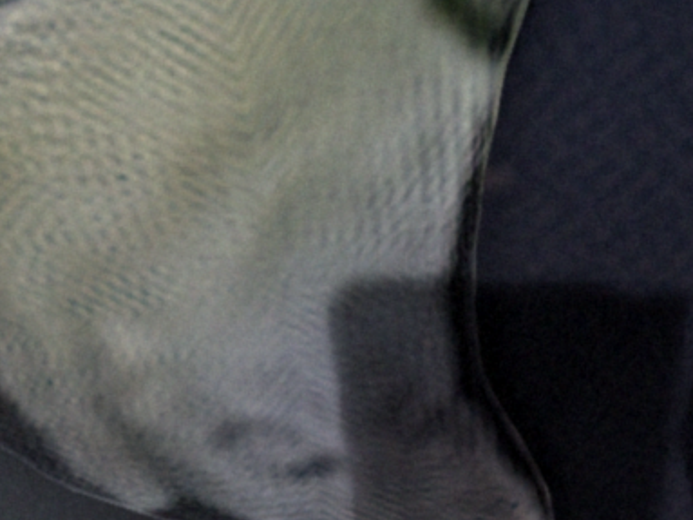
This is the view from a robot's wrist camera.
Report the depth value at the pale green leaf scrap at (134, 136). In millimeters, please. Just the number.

62

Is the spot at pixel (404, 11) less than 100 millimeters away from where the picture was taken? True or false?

true

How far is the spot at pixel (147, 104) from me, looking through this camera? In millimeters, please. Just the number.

61

